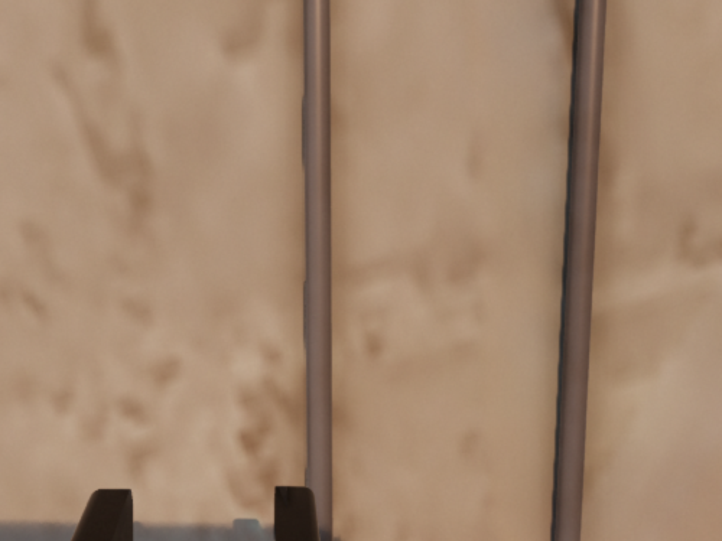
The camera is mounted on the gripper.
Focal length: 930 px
For this image, determine the depth of the point at (589, 173).
Answer: 22.6 cm
What is the distance between the point at (316, 445) and the point at (285, 499), measured point to point?
Answer: 7.9 cm
Which sits closer to the camera, the point at (282, 518) or the point at (321, 306), in this frame?
Answer: the point at (282, 518)
Depth reading at the point at (285, 499)?
Answer: 15.3 cm
camera to the point at (302, 530) distance pls
Answer: 14.3 cm
Estimate the distance from the camera to the point at (316, 445).
Answer: 23.2 cm
Can you estimate how far the point at (589, 173) is from the point at (282, 518)?
Answer: 12.0 cm
I'm wondering how far the point at (302, 530) is from the point at (321, 306).
Answer: 8.7 cm
